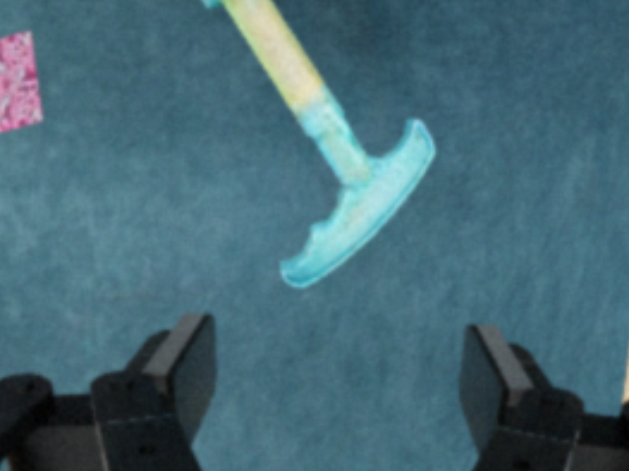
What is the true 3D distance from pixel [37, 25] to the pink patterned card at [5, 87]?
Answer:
0.044 m.
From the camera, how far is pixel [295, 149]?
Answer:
0.351 m.
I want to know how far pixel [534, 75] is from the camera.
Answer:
0.333 m.
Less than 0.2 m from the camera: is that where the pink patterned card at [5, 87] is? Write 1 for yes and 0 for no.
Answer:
0
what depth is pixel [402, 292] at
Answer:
0.371 m.
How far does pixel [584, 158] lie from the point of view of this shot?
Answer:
0.344 m.
